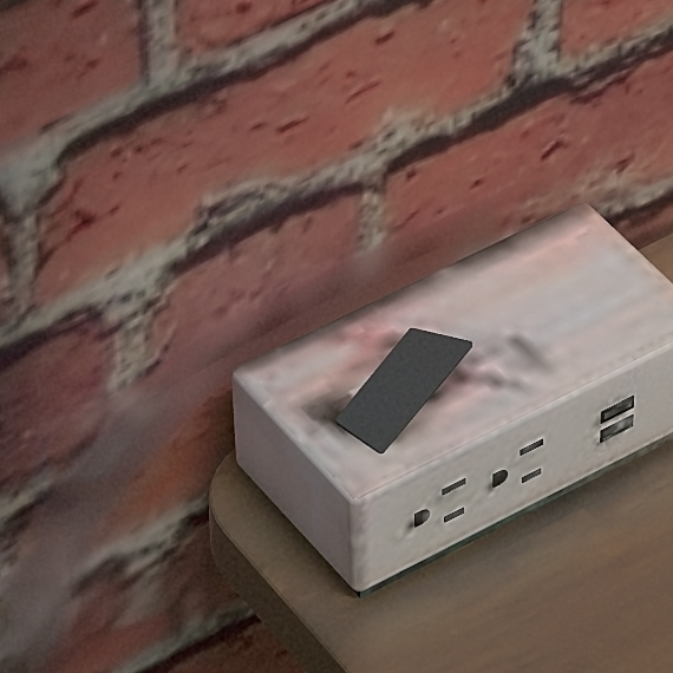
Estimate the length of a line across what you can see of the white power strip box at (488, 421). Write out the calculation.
Actual span ≈ 8.3 cm
Edges: (418, 280), (533, 510)
Span in the image = √((533 − 418)² + (510 − 280)²) = 257 px
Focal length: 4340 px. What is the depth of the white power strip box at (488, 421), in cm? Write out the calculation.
Distance from the camera = focal length × actual span / span in the image = 4340 × 8.3 / 257 = 140.2 cm
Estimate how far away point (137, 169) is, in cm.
130.5
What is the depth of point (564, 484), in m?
1.385
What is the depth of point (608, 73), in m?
1.422
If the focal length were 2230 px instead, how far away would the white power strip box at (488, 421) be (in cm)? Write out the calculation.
Distance from the camera = focal length × actual span / span in the image = 2230 × 8.3 / 257 = 72.0 cm
